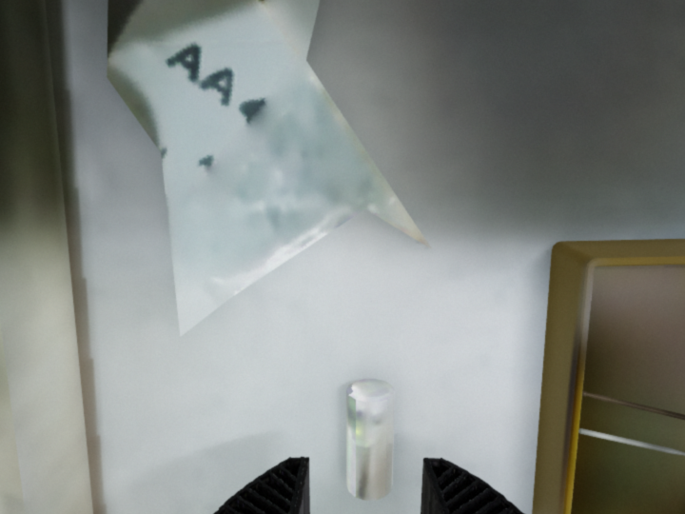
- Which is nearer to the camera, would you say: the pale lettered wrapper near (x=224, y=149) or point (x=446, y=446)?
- The pale lettered wrapper near (x=224, y=149).
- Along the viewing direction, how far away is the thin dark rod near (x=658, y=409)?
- 172 mm.
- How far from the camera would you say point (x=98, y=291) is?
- 173 mm.
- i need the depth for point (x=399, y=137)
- 159 mm.
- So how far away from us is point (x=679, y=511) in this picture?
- 184 mm.
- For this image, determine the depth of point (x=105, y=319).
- 175 mm.
